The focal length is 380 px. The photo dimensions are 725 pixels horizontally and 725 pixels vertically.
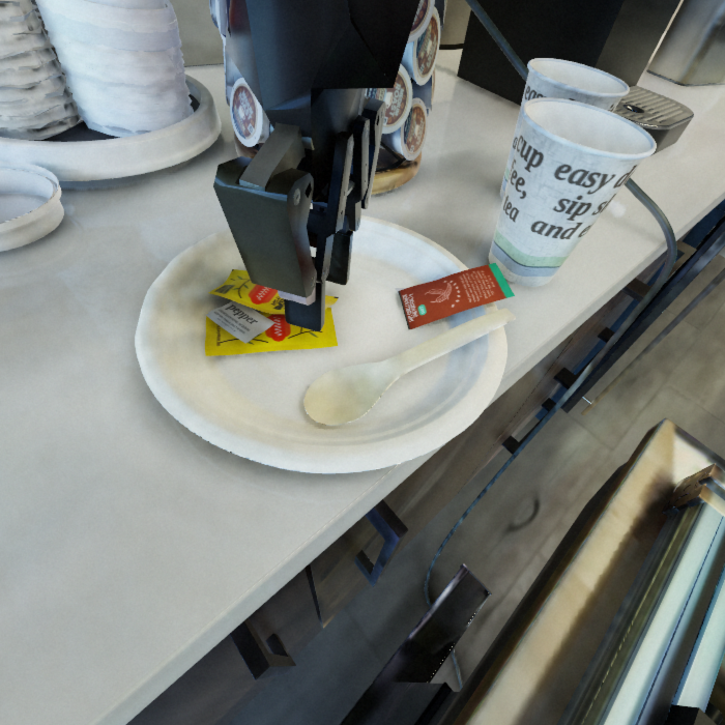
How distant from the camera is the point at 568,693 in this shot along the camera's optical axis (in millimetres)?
200

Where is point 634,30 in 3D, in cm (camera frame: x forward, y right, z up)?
(48.2, 37.8, 45.7)

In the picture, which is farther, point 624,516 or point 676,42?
point 676,42

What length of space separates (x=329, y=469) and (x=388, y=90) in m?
0.30

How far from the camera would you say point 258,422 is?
0.20 meters

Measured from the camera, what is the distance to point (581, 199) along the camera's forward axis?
9.17 inches

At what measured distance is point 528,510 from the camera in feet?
3.43

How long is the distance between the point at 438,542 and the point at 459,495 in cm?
14.3

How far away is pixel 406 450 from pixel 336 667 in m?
0.89

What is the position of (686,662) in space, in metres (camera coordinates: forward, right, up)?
(0.177, 0.166, -0.153)

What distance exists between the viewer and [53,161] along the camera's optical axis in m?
0.32

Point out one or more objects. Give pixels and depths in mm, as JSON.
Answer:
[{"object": "spoon", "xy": [355, 390], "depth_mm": 226}, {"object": "red chili sachet", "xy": [452, 291], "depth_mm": 263}, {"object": "round white holder", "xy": [134, 157], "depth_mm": 335}]

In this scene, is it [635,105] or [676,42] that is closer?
[635,105]

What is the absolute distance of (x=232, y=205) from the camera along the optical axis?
0.453ft

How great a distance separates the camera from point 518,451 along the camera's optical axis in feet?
2.30

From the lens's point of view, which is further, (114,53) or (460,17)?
(460,17)

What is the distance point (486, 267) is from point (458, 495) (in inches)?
36.69

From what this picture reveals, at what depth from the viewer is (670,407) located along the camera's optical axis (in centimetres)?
129.1
